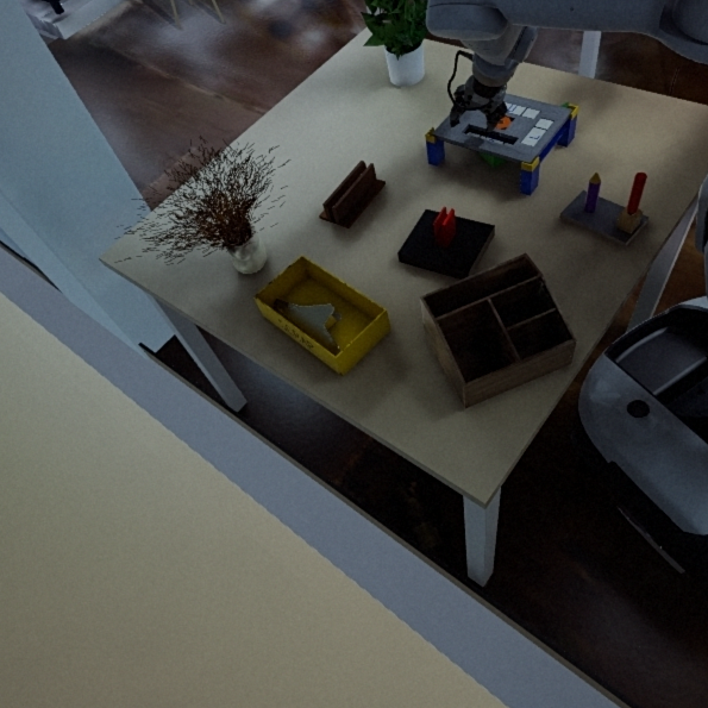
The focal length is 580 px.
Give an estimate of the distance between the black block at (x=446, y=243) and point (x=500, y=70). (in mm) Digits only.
312

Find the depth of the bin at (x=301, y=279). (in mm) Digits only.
1187

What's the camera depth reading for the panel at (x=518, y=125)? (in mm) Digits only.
1219

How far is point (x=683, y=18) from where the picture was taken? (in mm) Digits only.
637

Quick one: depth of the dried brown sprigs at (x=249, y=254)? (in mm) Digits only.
1189

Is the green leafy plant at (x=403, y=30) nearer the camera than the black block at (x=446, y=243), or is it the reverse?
black block

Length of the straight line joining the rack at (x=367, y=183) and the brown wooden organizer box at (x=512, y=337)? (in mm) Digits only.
538

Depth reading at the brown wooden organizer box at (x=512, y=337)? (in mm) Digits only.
946

